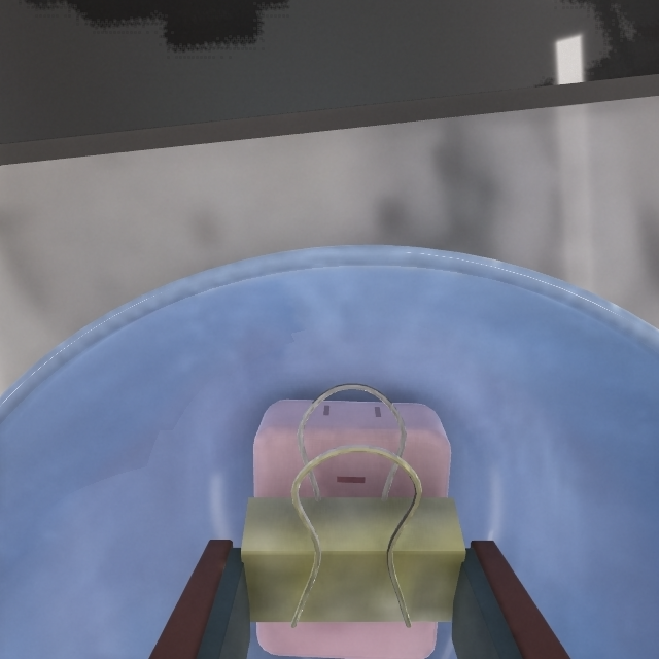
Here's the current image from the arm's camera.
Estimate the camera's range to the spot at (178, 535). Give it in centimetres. 14.7 centimetres
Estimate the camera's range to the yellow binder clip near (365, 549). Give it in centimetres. 9.1 centimetres
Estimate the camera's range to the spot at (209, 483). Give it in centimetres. 14.9 centimetres
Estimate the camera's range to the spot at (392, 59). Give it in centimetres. 13.6 centimetres
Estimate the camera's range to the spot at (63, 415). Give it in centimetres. 9.8 centimetres
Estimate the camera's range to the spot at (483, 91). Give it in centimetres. 13.8 centimetres
